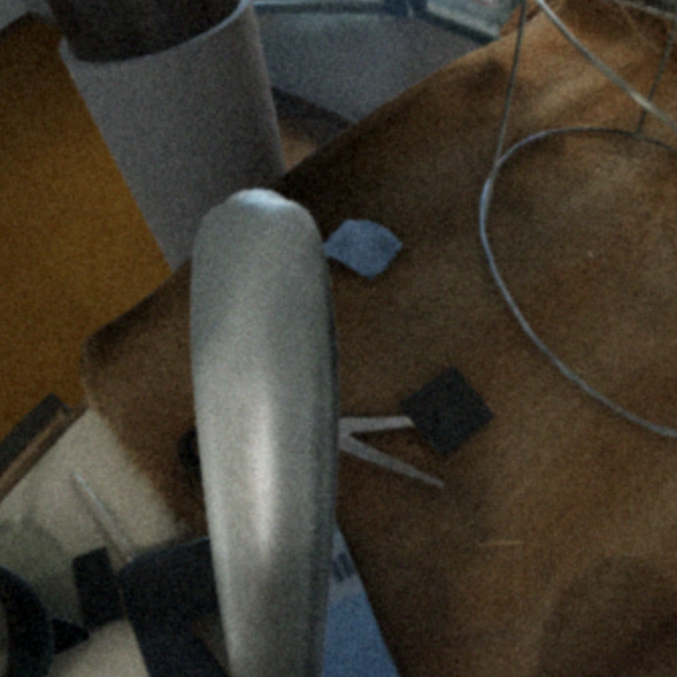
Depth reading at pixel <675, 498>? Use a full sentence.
Pixel <675, 498> lies at roughly 328 mm from the camera.

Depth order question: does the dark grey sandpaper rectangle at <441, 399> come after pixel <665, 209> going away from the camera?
no

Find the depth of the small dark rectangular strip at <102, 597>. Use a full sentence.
The camera is separated from the small dark rectangular strip at <102, 597> by 309 mm.

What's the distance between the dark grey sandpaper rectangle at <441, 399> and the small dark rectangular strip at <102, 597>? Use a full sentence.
Going straight from the dark grey sandpaper rectangle at <441, 399> to the small dark rectangular strip at <102, 597> covers 256 mm.

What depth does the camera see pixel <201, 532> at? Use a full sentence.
In this image, the depth of pixel <201, 532> is roughly 328 mm.

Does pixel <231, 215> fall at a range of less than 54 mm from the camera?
no

